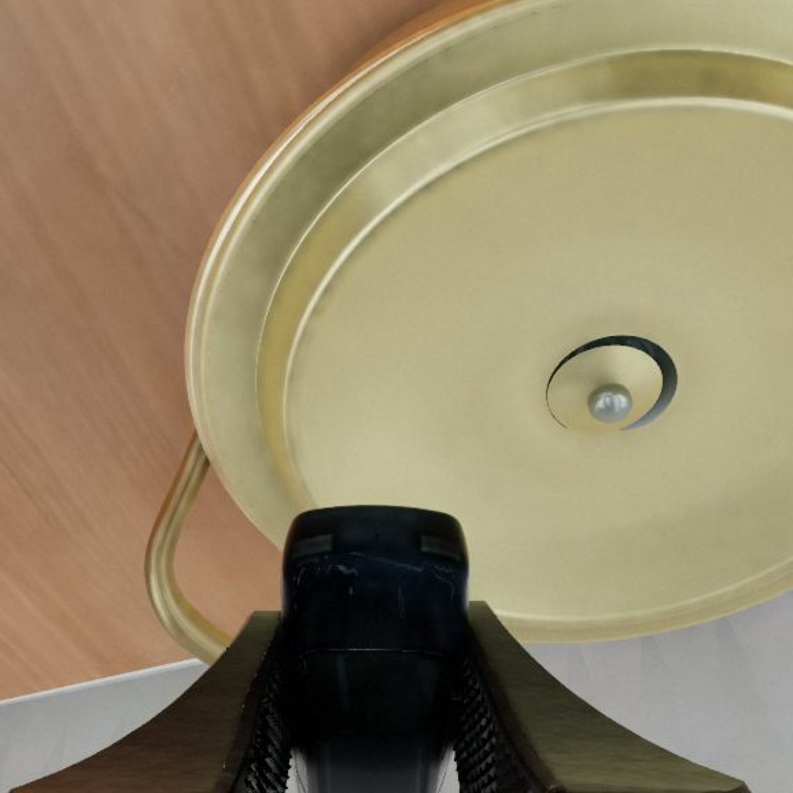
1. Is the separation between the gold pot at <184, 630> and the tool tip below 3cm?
no
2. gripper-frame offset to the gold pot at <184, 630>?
4.0cm to the left, 1.8cm down, 4.4cm forward
